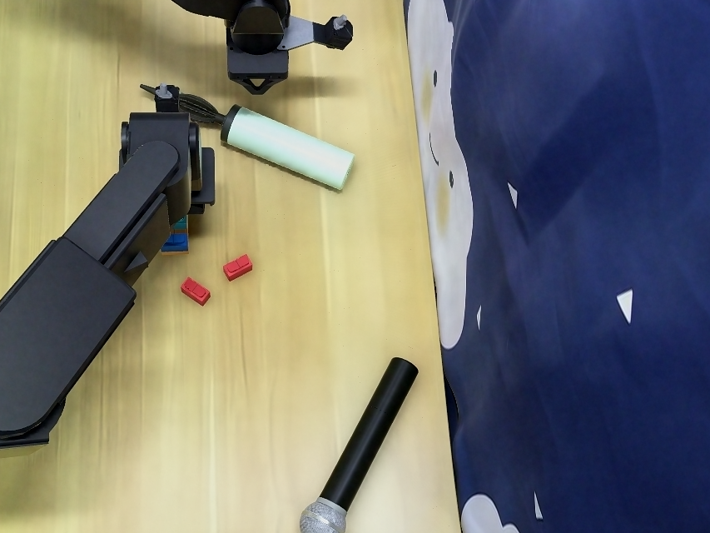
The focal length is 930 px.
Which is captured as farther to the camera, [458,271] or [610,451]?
[458,271]

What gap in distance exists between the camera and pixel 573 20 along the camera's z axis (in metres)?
0.598

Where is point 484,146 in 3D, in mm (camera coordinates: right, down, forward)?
(120, -112, 861)

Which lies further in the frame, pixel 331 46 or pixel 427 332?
pixel 427 332

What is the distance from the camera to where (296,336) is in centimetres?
110.2

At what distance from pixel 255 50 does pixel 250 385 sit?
0.378 meters

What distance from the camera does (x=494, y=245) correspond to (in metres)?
0.884

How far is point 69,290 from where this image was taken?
756 millimetres

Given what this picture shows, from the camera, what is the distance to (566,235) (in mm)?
695

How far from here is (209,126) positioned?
1183 millimetres

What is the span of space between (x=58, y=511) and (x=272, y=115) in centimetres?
54.2

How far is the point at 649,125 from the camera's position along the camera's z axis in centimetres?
55.1

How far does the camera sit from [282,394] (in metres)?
1.076

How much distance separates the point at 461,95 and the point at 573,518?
0.413 m

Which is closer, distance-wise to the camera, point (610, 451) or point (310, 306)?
point (610, 451)

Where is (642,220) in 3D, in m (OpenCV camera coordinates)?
(0.179, -0.029, 0.575)

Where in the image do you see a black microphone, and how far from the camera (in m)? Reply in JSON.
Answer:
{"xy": [333, 520], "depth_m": 0.987}

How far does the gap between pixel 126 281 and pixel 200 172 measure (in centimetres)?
16.0
